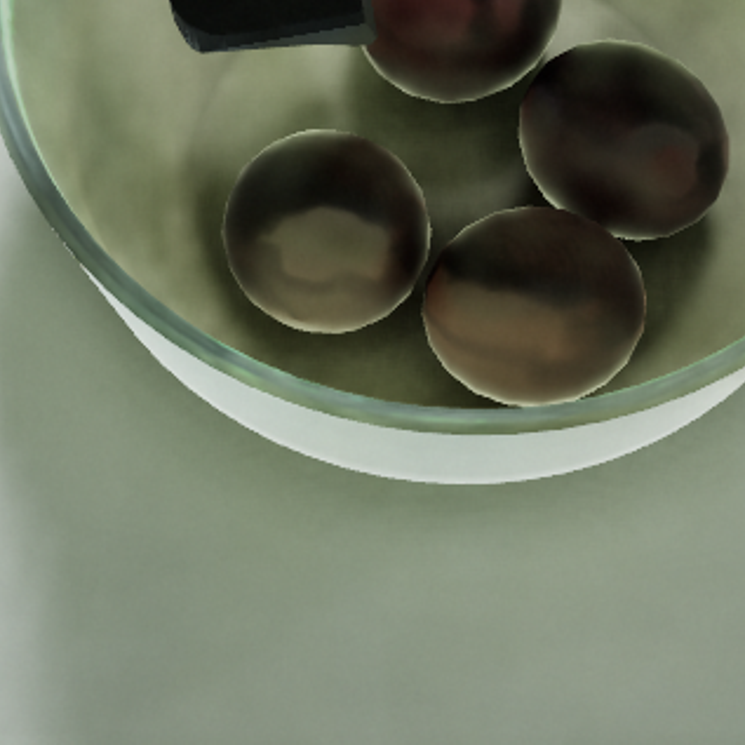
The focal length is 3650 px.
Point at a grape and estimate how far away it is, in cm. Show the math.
Pixel: (287, 207)
Endpoints: (234, 185), (418, 277)
Size in pixels = √((418 − 234)² + (277 − 185)²) = 206 px
True size ≈ 2.6 cm
Distance from the camera = focal length × true size / size in pixels = 3650 × 2.6 / 206 = 46.1 cm
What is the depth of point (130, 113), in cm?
47.4
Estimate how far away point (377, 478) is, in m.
0.47
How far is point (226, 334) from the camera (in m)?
0.47
